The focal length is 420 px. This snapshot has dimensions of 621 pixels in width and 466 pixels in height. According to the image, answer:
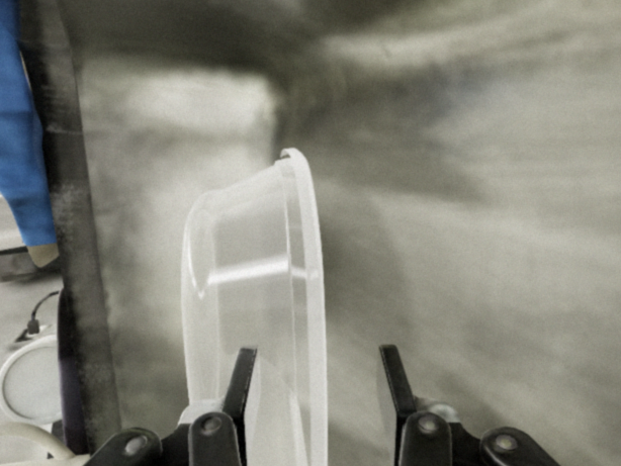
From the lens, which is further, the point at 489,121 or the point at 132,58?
the point at 132,58

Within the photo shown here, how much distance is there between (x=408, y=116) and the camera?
15.7 cm

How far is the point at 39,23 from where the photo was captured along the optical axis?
0.497 feet

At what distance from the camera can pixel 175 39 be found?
0.185m

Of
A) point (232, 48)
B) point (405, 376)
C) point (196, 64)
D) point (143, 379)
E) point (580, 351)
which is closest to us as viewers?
point (580, 351)

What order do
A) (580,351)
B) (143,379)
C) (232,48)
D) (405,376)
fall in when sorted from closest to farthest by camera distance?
(580,351) → (405,376) → (232,48) → (143,379)

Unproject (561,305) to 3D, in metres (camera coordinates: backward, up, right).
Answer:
(-0.115, -0.020, 0.068)

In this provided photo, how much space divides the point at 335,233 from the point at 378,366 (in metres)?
0.085

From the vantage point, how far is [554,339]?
11.8cm

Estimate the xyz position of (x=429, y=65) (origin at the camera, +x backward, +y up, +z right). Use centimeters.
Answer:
(-14.1, 5.6, 4.0)

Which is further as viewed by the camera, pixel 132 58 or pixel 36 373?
pixel 36 373

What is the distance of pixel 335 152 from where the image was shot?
21.0cm

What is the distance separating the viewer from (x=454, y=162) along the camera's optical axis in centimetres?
14.0

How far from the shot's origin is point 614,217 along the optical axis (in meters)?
0.098

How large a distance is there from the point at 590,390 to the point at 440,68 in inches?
4.10

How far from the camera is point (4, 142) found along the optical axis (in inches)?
7.04

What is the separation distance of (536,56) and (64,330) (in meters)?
0.431

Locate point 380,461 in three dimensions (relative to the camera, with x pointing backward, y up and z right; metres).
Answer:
(-0.213, -0.115, 0.035)

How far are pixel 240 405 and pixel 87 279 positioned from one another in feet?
0.532

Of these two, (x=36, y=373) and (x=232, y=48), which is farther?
(x=36, y=373)

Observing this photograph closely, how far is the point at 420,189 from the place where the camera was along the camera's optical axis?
0.518ft

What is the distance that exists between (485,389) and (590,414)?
0.036m

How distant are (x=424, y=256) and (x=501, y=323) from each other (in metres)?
0.038
